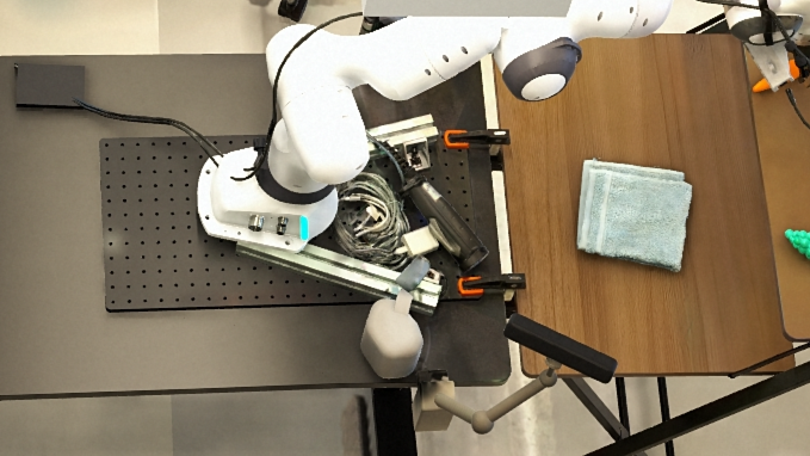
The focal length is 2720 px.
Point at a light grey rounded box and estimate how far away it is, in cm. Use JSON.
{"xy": [397, 334], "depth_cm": 423.1}
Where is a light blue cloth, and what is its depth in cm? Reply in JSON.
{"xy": [651, 232], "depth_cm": 448.5}
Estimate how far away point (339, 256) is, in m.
4.336
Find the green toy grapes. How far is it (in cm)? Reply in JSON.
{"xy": [801, 241], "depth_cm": 435.7}
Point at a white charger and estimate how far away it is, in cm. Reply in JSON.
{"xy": [415, 242], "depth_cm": 438.6}
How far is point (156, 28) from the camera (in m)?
5.354
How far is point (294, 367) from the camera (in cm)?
429.1
